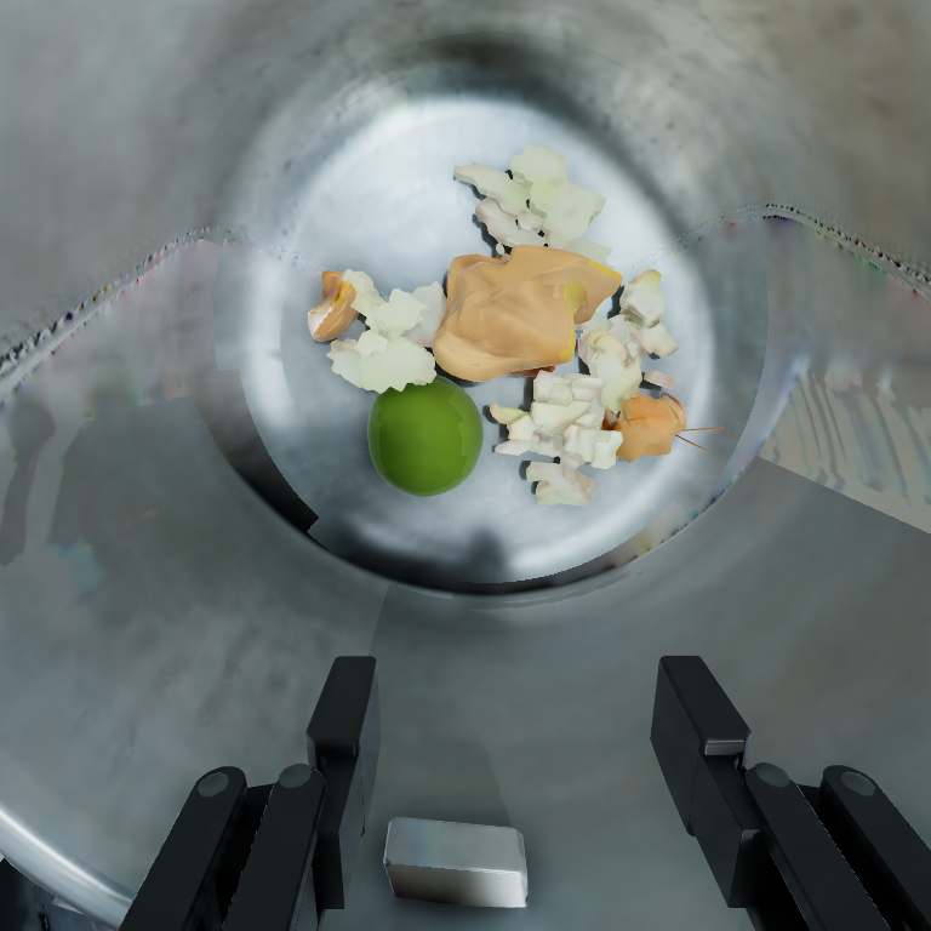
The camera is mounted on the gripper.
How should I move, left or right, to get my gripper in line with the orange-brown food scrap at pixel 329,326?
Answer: left
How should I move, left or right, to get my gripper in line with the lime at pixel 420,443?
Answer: left
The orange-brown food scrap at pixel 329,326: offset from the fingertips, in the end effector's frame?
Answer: left 6.3 cm / up 5.7 cm / forward 14.6 cm
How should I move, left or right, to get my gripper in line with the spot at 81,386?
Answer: left
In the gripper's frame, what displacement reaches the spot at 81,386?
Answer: left 11.6 cm / up 4.5 cm / forward 7.4 cm
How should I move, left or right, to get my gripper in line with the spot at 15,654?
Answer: left
